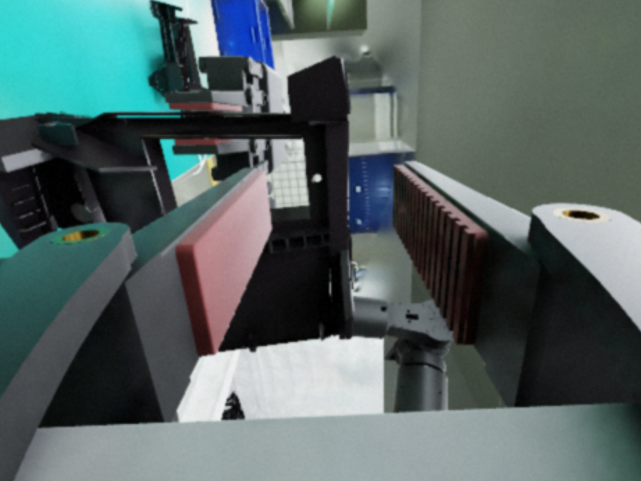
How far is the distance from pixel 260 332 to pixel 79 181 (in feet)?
0.450

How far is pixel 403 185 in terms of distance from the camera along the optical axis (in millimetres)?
103

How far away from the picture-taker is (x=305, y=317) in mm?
242

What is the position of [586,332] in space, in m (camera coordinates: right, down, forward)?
(0.033, 0.012, 0.043)

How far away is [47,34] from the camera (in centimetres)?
46.1

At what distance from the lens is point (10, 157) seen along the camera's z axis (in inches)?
6.12

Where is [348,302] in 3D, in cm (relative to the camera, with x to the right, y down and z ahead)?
(1.6, 3.5, 19.9)

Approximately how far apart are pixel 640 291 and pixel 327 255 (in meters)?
0.197

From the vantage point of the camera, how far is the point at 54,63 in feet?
1.540

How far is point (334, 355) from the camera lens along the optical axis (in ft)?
5.689

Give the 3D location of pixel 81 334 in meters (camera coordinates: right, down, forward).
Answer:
(-0.020, 0.008, 0.031)

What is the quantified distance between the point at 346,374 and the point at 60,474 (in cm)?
189.0

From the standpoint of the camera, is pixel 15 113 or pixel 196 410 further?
pixel 196 410

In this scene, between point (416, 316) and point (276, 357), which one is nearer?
point (416, 316)

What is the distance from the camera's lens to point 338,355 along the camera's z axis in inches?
68.27

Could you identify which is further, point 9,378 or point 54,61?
point 54,61

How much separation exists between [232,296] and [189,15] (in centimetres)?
112.9

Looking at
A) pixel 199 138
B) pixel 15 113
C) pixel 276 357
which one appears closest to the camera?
pixel 199 138

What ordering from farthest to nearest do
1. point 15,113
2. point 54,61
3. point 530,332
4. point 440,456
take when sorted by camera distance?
point 54,61 > point 15,113 > point 530,332 > point 440,456

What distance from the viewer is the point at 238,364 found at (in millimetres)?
1756

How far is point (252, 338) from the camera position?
0.236 m

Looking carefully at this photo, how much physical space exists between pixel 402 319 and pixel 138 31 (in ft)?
2.390
